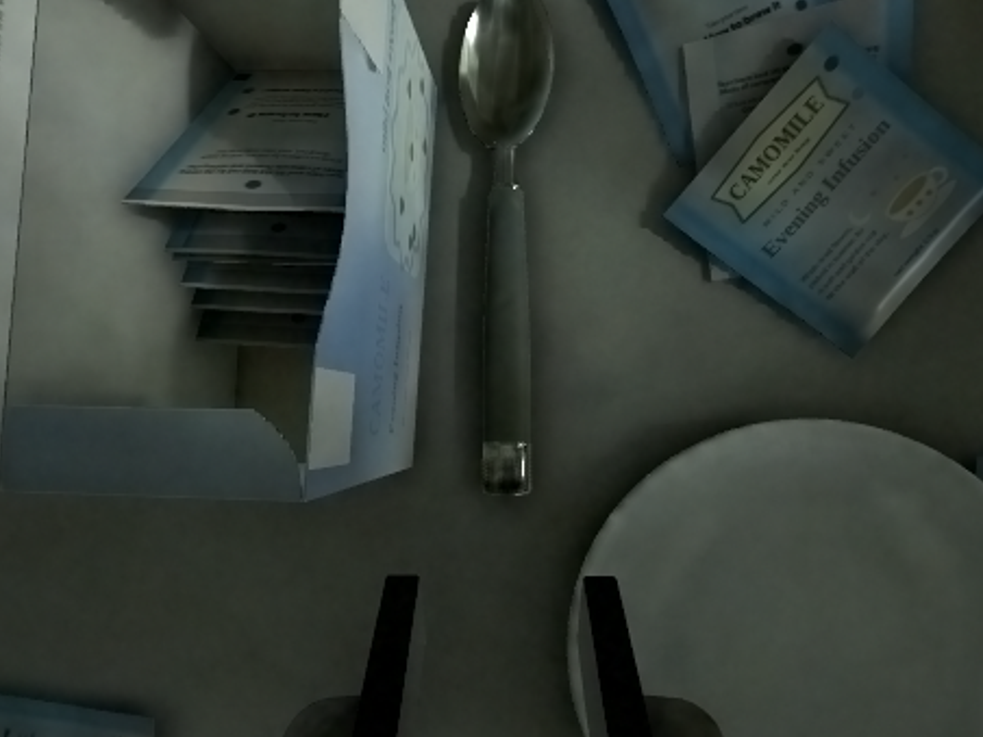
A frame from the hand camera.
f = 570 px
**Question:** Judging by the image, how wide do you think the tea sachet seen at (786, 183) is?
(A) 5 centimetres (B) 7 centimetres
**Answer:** B

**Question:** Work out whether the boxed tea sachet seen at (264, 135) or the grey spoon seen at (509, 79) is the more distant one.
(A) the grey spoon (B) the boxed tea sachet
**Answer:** A

